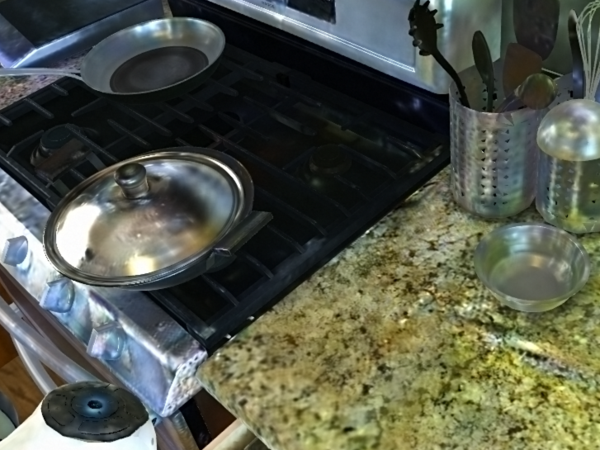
distance camera to the small bowl located at 555,264	920 mm.
distance camera to the metal ladle located at 579,120	766 mm.
distance camera to the silver pan lid located at 167,226	907 mm.
distance camera to the grate located at 343,225	1014 mm.
